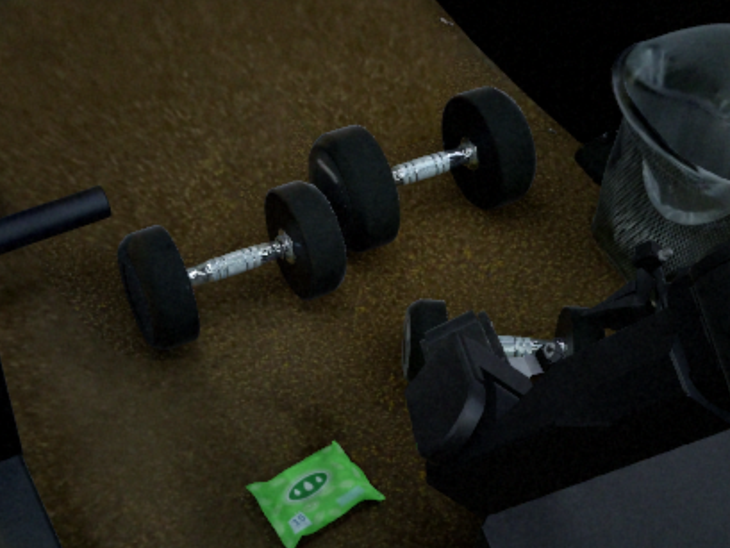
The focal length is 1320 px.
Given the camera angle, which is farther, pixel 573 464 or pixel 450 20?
pixel 450 20

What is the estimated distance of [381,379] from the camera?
167.6 centimetres

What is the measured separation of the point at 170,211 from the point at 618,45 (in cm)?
65.5

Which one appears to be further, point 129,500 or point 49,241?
point 49,241

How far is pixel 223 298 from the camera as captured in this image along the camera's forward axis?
173.4 centimetres

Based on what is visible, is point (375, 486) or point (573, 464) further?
point (375, 486)

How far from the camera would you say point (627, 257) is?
1.80 metres

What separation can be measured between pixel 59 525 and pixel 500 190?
2.358 ft

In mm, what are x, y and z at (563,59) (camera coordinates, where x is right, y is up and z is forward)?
(287, 310, 1903)

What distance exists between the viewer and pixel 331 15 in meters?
2.11

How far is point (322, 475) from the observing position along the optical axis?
1.54 meters

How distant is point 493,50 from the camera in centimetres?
204.7

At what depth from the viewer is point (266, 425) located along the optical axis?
1.62 m

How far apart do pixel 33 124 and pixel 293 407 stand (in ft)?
2.00

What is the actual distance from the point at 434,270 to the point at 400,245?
0.06 metres

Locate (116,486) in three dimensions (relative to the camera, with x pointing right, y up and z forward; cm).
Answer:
(-29.1, -24.9, 154.8)

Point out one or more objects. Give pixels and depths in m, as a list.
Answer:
- large black dumbbell (347,174): 1.686 m
- green wet wipe packet (304,502): 1.521 m

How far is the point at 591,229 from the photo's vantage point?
186.1cm
